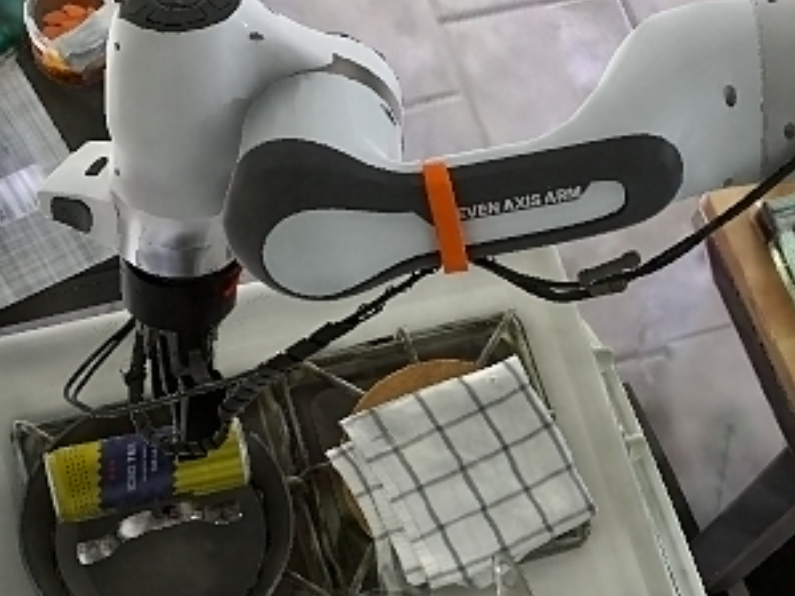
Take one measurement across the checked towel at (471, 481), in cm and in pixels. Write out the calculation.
Real size ≈ 17.4 cm
Endpoints: (367, 521), (568, 445)
Size in pixels = √((568 - 367)² + (521 - 445)²) = 215 px
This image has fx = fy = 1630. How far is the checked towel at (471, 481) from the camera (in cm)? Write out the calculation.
Distance = focal length × real size / size in pixels = 1630 × 17.4 / 215 = 131.9 cm
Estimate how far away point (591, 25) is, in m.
2.611
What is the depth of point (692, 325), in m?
2.478
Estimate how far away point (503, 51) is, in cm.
256.8
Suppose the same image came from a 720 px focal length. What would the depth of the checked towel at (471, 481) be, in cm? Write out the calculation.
Distance = focal length × real size / size in pixels = 720 × 17.4 / 215 = 58.3 cm
